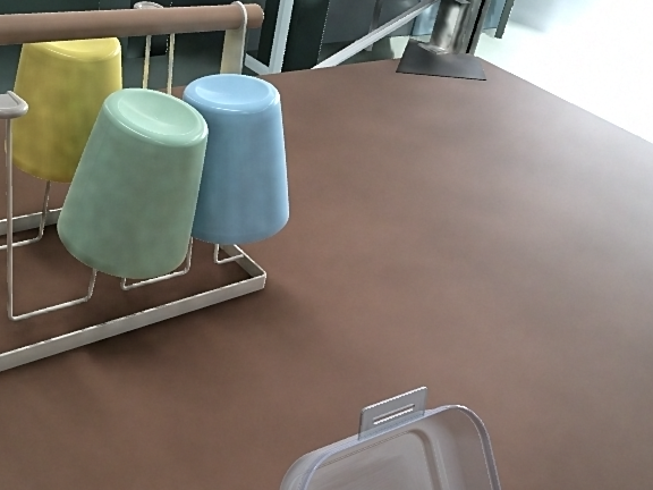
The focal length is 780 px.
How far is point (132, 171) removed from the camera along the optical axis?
404mm

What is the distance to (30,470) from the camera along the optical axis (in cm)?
39.9

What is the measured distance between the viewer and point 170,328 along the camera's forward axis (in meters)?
0.513

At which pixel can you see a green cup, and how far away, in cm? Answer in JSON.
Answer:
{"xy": [105, 199], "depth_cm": 41.3}

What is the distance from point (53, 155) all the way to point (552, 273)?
41.5 cm

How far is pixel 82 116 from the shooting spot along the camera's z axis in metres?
0.485

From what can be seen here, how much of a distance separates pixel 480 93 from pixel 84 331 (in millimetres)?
699

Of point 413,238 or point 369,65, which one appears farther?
point 369,65

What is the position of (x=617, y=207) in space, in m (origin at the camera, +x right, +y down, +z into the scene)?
(0.300, -0.039, 0.815)

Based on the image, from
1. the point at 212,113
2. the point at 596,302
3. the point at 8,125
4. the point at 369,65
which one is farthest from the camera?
the point at 369,65

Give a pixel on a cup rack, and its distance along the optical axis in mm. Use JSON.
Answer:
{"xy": [11, 28], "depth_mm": 413}

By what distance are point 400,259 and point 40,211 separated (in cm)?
28.6

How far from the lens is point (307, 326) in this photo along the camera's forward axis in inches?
21.44

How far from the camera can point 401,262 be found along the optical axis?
2.098 feet

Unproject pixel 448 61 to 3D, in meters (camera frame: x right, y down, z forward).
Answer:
(0.172, -0.258, 1.111)

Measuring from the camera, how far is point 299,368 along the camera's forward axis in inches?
19.94

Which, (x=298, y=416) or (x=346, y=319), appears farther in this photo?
(x=346, y=319)

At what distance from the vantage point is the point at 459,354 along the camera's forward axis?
1.814 feet

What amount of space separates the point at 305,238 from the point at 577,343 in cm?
22.5
